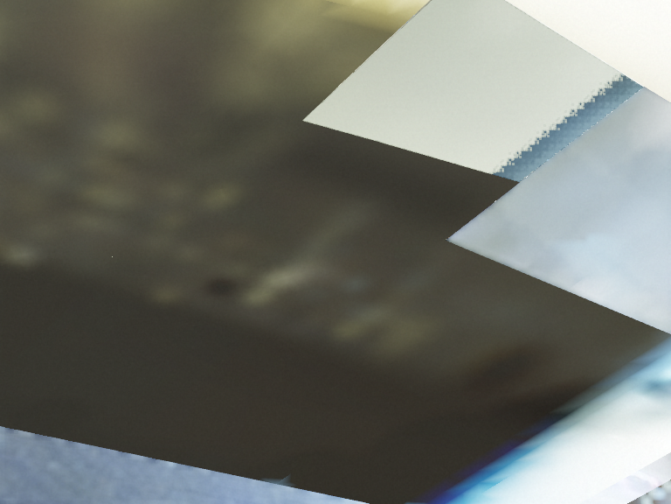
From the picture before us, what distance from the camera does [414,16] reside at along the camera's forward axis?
2.843 meters

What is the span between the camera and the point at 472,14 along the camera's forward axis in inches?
113.06

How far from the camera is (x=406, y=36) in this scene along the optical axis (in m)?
2.892

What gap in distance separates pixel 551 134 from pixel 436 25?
22.89 inches

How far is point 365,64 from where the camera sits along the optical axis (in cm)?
294.5

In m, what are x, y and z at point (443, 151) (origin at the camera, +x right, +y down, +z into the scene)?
(0.291, -0.270, 3.272)

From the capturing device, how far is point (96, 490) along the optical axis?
412.1 cm

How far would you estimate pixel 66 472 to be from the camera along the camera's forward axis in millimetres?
4080

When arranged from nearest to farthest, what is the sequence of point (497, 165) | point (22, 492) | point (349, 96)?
point (349, 96)
point (497, 165)
point (22, 492)

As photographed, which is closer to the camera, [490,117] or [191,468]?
[490,117]

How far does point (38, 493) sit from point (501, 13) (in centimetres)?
219.8

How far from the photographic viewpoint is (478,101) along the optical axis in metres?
3.131

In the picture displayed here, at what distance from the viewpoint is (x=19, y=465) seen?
13.009ft

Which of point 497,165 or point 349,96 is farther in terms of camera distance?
point 497,165

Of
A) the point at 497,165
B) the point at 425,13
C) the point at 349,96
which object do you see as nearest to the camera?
the point at 425,13

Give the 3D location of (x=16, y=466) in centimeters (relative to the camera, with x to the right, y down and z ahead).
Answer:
(-104.1, 69.9, 395.4)

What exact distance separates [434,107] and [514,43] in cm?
27.0

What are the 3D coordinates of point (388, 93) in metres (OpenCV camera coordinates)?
(0.133, -0.398, 3.043)

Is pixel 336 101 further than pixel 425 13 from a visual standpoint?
Yes

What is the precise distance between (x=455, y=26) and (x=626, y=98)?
23.78 inches

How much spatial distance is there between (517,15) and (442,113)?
35.5cm

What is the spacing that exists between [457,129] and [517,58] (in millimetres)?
275

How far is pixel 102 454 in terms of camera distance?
13.866 feet
